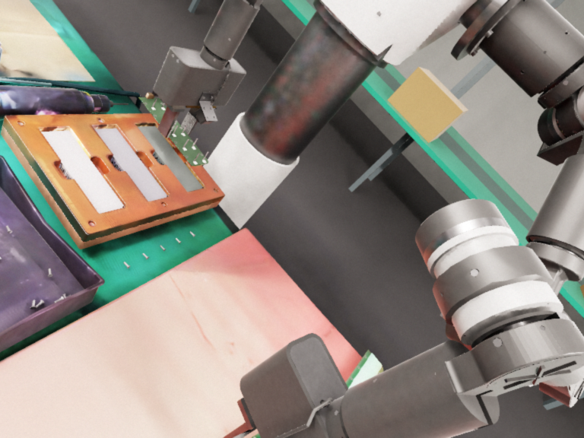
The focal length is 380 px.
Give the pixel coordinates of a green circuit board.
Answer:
(198, 157)

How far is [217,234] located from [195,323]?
0.205 m

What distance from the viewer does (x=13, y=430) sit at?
355 millimetres

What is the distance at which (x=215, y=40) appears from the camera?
1.833 feet

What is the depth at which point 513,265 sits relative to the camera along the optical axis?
0.662 feet

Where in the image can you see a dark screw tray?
(0, 323)

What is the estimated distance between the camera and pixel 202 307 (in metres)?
0.568

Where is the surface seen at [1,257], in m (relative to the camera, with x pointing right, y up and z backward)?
(-0.352, -0.046, -0.454)

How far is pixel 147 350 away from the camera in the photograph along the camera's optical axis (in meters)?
0.478

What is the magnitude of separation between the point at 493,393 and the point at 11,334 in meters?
0.447

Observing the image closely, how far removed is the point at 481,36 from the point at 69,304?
701 millimetres

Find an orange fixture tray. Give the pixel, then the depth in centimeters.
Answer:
(46, 163), 53.4 centimeters

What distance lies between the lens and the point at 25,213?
0.498 meters

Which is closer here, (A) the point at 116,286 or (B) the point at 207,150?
(A) the point at 116,286

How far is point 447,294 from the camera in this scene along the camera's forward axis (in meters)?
0.218

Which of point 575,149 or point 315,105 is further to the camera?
point 315,105

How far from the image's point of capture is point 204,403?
477 millimetres

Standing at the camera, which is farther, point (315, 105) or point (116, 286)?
point (315, 105)

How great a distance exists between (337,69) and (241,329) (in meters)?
0.495

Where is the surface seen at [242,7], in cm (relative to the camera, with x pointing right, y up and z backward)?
(-7.1, 29.7, -52.9)
